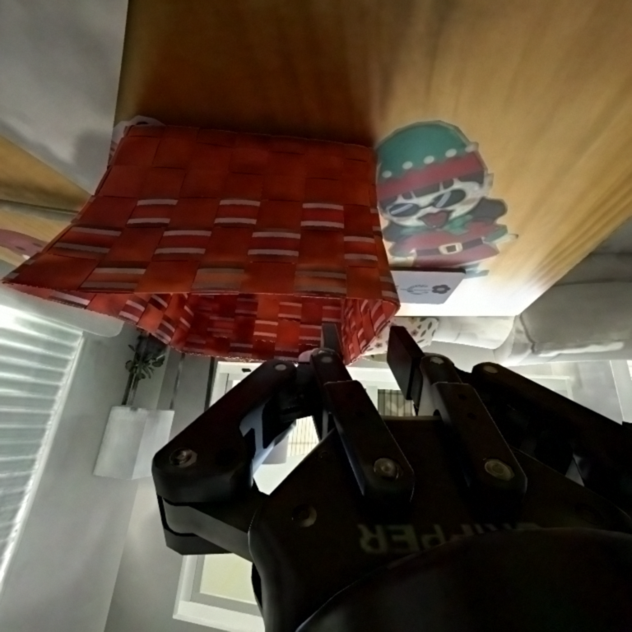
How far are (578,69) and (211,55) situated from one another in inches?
5.28

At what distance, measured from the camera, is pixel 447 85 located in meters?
0.123

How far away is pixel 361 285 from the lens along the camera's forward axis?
0.370 feet

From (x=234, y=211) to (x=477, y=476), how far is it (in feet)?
0.391

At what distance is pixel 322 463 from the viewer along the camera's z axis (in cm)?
7.9

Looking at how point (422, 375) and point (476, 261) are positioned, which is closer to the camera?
point (422, 375)

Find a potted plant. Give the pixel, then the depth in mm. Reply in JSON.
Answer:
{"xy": [152, 350], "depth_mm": 1723}

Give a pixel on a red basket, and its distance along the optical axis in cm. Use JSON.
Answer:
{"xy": [168, 247], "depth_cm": 11.8}

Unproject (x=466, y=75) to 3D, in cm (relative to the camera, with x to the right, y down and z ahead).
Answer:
(5.6, -9.0, 11.9)

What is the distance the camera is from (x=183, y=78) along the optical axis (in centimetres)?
12.8

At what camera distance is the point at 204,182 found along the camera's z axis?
13.4 cm

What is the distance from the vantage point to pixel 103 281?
0.105 m

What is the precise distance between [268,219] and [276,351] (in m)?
0.126

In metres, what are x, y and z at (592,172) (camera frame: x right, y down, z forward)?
(0.136, -0.071, 0.156)

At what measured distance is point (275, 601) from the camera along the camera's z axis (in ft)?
0.172

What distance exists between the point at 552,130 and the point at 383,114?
74mm

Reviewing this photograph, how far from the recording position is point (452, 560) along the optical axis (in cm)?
3.7

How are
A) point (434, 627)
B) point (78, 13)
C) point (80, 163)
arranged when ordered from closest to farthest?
1. point (434, 627)
2. point (78, 13)
3. point (80, 163)

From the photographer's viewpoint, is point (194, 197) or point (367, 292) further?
point (194, 197)
